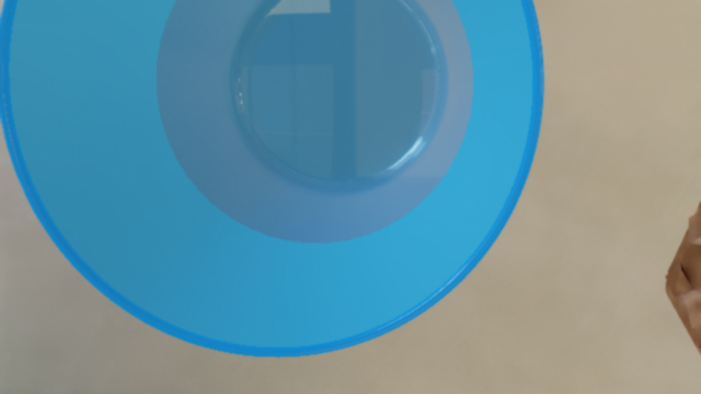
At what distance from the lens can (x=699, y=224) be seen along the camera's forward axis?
0.066 metres

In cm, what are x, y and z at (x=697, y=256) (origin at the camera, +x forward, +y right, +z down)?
(6.7, 3.3, 0.6)

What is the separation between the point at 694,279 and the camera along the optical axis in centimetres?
6.7

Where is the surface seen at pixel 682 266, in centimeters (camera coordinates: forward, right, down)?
(6.9, 3.2, 0.7)

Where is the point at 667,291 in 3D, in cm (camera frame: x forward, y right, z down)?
(7.2, 3.2, 1.0)

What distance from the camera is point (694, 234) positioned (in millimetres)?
66

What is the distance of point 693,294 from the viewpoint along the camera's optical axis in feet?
0.217

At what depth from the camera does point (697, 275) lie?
67 millimetres

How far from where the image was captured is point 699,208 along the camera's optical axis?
6.8cm

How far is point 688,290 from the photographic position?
68 mm

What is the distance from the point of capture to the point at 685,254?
69mm

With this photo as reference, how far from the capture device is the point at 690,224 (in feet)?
0.220
